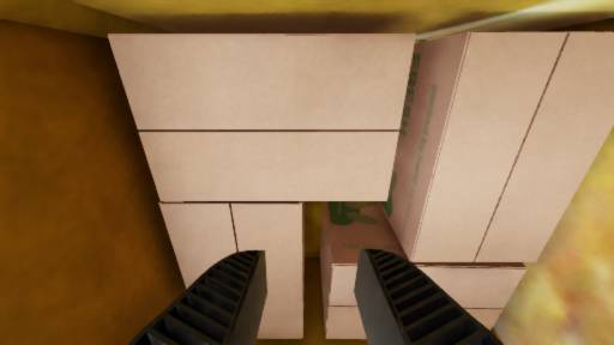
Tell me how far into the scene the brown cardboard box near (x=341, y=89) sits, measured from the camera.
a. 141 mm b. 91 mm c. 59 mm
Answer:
a
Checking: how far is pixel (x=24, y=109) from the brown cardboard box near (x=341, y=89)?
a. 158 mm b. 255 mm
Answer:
a
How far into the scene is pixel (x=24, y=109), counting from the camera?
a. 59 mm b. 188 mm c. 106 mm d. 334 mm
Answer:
c
